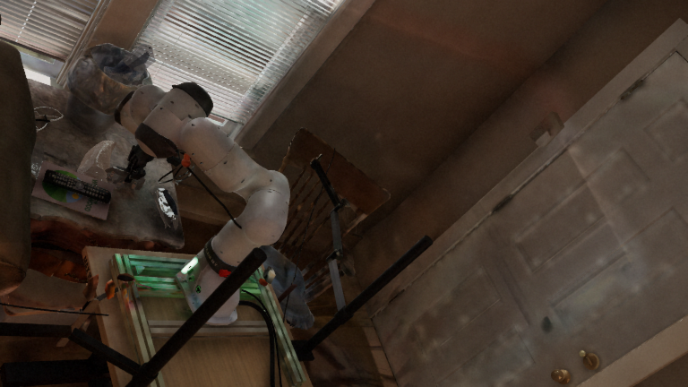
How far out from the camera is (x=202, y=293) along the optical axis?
174.1cm

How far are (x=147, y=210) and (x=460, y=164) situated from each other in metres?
1.802

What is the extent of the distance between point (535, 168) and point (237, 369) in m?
1.851

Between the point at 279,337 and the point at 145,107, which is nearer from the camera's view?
the point at 145,107

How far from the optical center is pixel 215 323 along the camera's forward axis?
174.7 cm

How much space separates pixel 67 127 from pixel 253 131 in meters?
0.875

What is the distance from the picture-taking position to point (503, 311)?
2987mm

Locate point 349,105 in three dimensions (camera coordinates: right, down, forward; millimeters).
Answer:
(27, -414, 2984)

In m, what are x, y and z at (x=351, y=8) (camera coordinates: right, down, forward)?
(0.031, -0.747, 2.572)

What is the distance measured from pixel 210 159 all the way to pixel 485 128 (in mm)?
2112

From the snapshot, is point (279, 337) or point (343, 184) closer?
point (279, 337)

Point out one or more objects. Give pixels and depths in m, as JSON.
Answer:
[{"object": "black remote control", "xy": [60, 181], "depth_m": 1.973}, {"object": "eyeglasses", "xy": [41, 112], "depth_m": 2.166}]

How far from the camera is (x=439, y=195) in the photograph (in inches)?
136.90

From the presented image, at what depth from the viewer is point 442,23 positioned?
2798 mm

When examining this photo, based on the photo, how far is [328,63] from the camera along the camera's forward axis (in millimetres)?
2764

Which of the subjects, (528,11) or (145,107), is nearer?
(145,107)

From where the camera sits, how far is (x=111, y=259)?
5.632ft

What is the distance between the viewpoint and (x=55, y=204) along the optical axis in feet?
6.405
